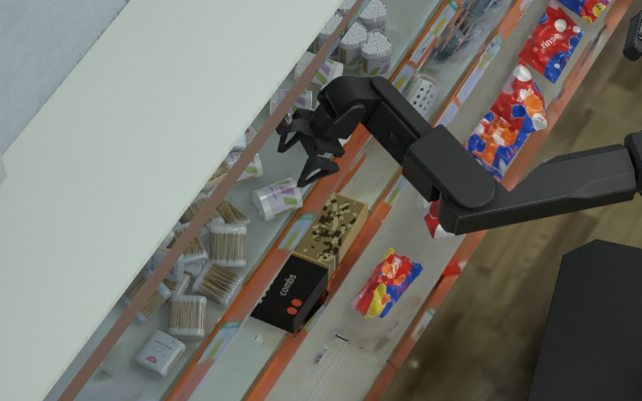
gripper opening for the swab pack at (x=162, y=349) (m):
0.06
